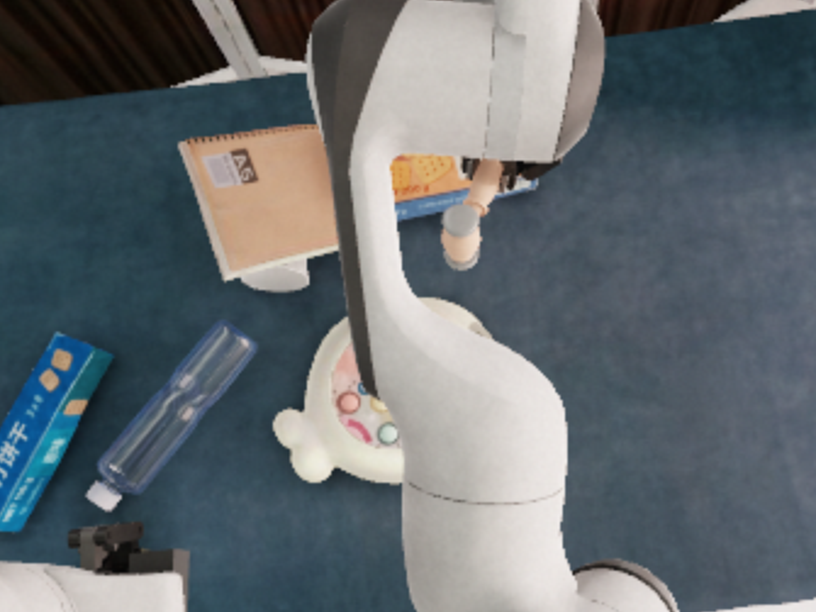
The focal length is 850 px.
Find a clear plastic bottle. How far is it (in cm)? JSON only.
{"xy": [200, 393], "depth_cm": 92.0}
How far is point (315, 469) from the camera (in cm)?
90.1
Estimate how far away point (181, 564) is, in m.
0.495
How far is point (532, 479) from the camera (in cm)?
52.9
